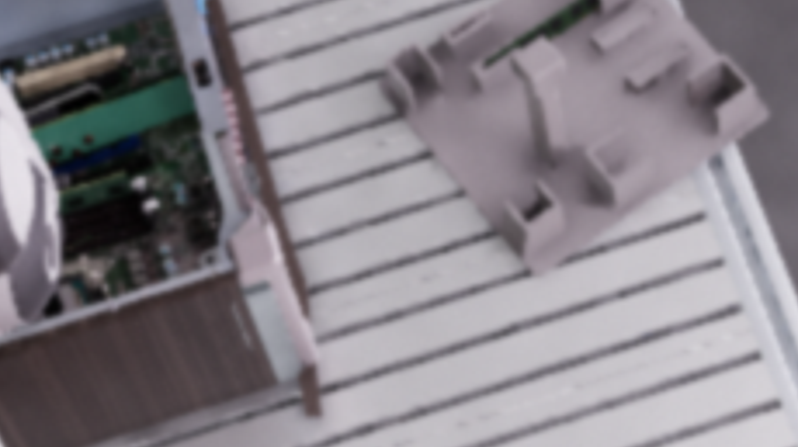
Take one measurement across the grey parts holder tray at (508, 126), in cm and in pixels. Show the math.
Physical size ≈ 21.9 cm
Edge pixels: (451, 176), (682, 15)
Size in pixels = √((682 - 451)² + (176 - 15)²) = 282 px
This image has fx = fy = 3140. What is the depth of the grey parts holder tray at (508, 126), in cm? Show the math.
Depth = focal length × physical size / size in pixels = 3140 × 21.9 / 282 = 243.9 cm
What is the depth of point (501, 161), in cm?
235.6
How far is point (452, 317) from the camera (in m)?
2.30
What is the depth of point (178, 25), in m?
2.25
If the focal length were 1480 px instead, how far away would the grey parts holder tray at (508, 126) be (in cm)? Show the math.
Depth = focal length × physical size / size in pixels = 1480 × 21.9 / 282 = 114.9 cm
